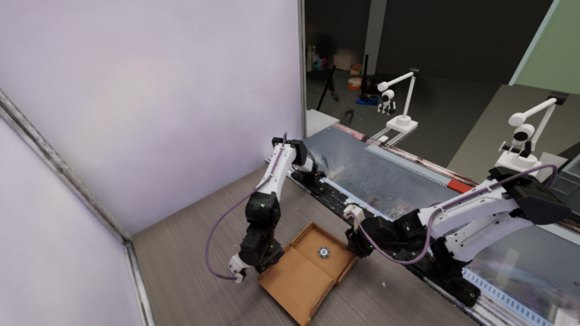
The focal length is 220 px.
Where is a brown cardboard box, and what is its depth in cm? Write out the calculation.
Position in the image: (286, 279)
Edge pixels: (280, 304), (339, 240)
Apparent span = √((339 - 280)² + (304 - 240)²) = 87 px
Real span ≈ 29.8 cm
Distance from the camera = focal length · real span / apparent span = 220 · 29.8 / 87 = 75.4 cm
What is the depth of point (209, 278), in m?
0.759
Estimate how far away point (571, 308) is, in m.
0.625
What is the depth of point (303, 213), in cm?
95.0
